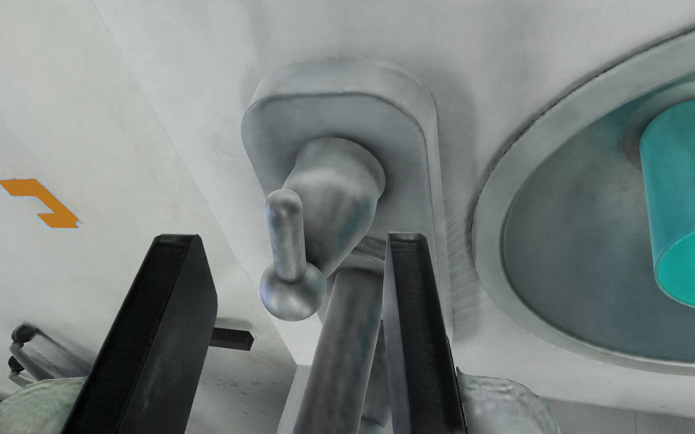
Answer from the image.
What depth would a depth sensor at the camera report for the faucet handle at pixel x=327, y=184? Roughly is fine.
Close to 13 cm.
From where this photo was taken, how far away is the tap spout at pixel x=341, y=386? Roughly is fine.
It's roughly 14 cm from the lens.
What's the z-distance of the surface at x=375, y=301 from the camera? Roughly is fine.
The surface at x=375, y=301 sits about 17 cm away.
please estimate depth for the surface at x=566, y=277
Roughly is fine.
Somewhere near 21 cm.
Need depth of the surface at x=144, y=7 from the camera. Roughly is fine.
About 14 cm from the camera.
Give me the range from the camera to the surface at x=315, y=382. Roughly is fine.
It's about 15 cm away.
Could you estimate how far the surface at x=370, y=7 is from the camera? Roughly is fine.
The depth is 12 cm.
